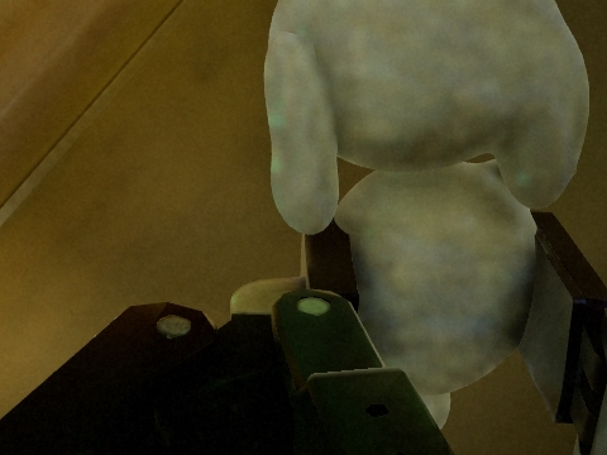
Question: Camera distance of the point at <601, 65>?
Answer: The point at <601, 65> appears at a camera distance of 24.3 centimetres.

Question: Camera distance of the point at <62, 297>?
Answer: The point at <62, 297> appears at a camera distance of 20.0 centimetres.

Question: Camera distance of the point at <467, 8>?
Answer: The point at <467, 8> appears at a camera distance of 12.5 centimetres.

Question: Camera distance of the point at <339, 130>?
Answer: The point at <339, 130> appears at a camera distance of 13.4 centimetres.

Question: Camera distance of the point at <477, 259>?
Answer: The point at <477, 259> appears at a camera distance of 15.0 centimetres.

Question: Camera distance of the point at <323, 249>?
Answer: The point at <323, 249> appears at a camera distance of 15.2 centimetres.

